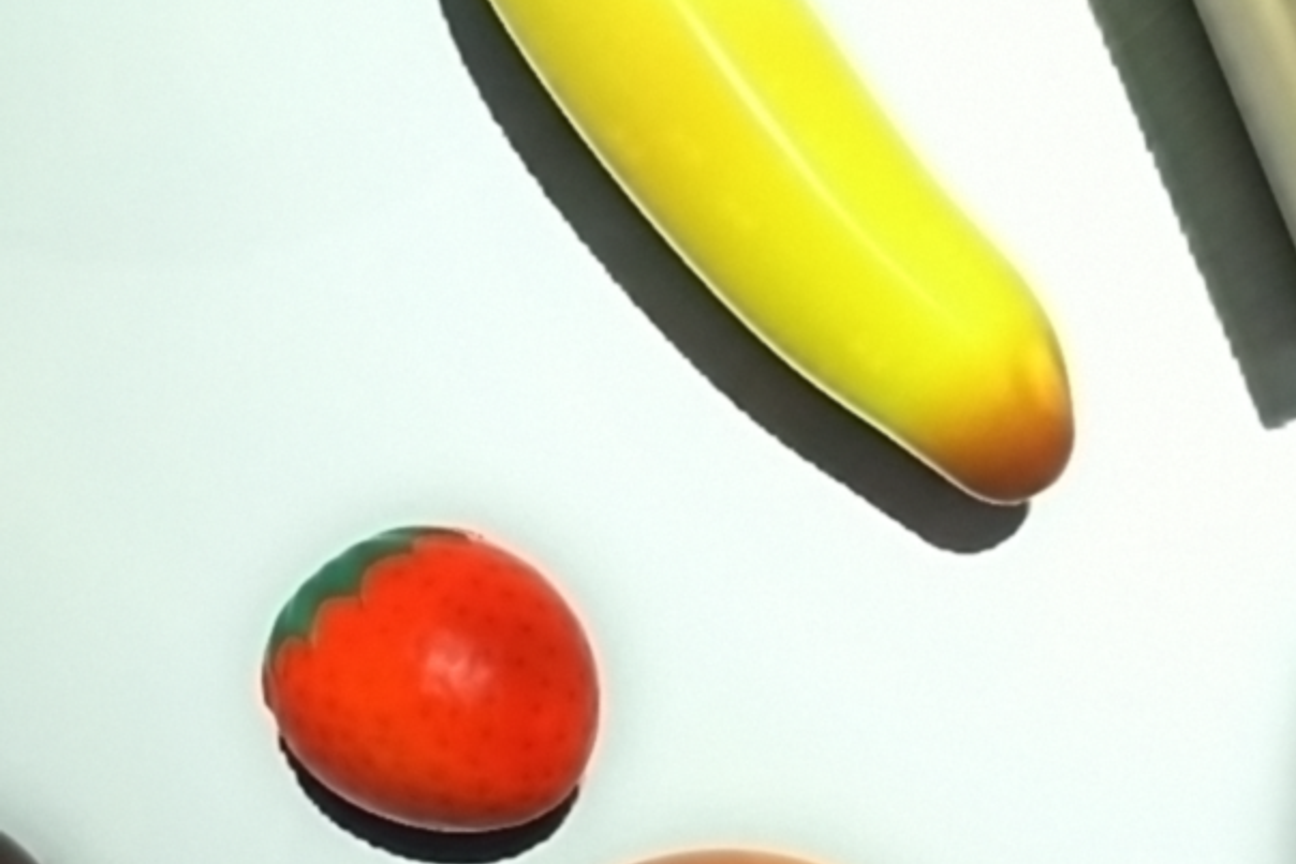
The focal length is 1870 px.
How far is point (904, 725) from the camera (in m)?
0.282
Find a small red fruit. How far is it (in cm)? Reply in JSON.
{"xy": [389, 667], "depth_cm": 24.1}
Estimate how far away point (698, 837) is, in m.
0.284
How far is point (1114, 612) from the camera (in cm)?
28.0
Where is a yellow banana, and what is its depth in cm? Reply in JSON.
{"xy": [762, 153], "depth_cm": 24.0}
